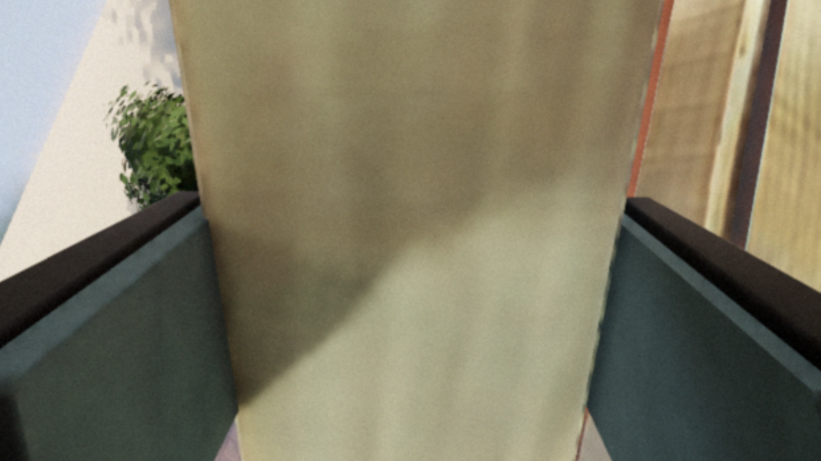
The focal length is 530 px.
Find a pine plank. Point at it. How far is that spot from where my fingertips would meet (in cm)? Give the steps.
Where the fingertips would meet: at (414, 303), depth: about 7.2 cm
Pine plank: at (711, 162), depth: about 23.3 cm
Ahead = object depth - fingertip depth = 23.3 - 7.2 = 16.1 cm
Right of the fingertips: about 12.8 cm
Down from the fingertips: about -3.2 cm
Straight-line distance = sqrt(ahead^2 + right^2 + down^2) = sqrt(16.1^2 + 12.8^2 + (-3.2)^2) = 20.8 cm
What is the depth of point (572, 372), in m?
0.069
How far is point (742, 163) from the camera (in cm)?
23.2
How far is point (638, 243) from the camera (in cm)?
5.7
